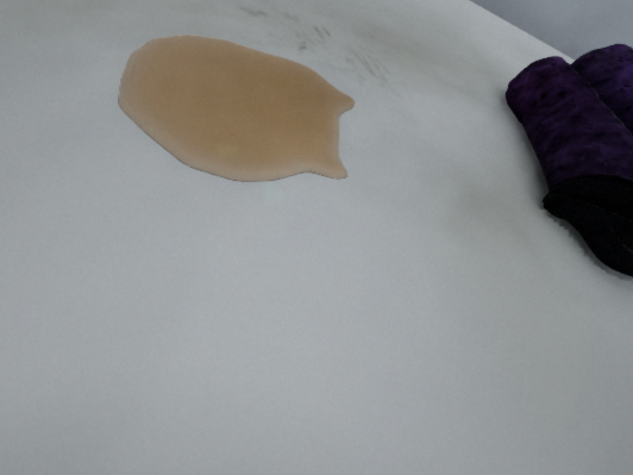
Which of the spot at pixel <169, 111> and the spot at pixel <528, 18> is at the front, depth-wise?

The spot at pixel <169, 111>.

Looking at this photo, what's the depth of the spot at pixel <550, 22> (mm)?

Its depth is about 279 mm.

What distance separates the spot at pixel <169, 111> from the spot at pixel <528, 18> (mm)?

Close to 395 mm.

